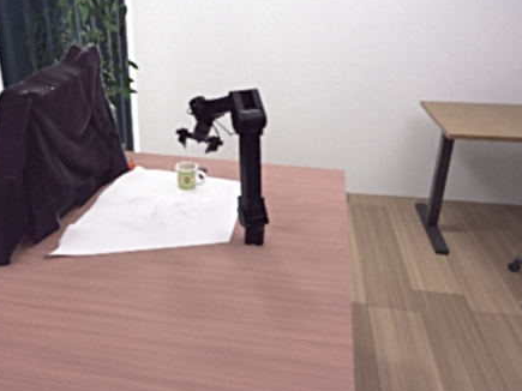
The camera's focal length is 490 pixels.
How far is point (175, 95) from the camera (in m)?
3.659
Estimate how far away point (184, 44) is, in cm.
350.4
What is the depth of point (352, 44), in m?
3.268
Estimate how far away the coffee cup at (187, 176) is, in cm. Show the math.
Physical size ≈ 11.1 cm
Edge pixels: (176, 176), (206, 176)
Size in the image = 206 - 176 = 30 px
Depth = focal length × physical size / size in the image = 490 × 11.1 / 30 = 181.3 cm
